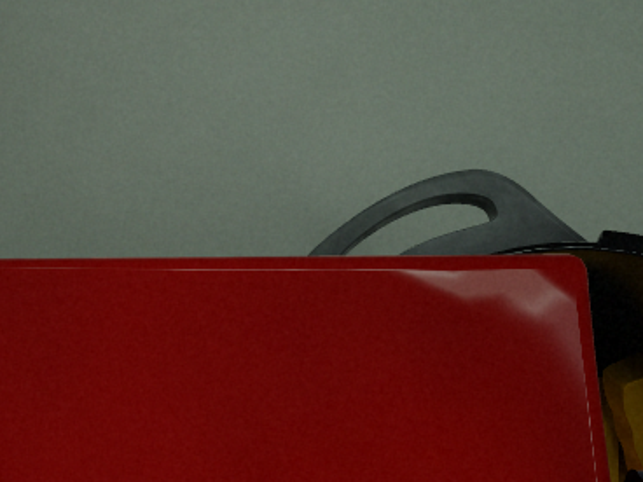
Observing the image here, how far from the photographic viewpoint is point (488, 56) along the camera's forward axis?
0.27 meters

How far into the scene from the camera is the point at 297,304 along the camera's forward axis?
85 mm

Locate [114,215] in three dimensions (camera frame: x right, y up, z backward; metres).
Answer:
(-0.059, 0.007, -0.257)

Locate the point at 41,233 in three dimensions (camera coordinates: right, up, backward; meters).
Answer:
(-0.080, 0.002, -0.256)

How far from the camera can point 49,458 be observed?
3.24 inches

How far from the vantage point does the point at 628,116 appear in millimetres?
264

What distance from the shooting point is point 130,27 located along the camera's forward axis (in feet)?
0.89

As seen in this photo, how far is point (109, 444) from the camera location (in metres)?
0.08

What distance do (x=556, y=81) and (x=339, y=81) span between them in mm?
63

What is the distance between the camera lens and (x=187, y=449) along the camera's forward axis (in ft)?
0.27

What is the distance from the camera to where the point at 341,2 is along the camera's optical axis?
273 millimetres

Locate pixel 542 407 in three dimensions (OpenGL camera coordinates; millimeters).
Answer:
(21, -16, -84)

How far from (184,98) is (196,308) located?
189mm

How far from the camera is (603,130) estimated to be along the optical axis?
0.864 feet
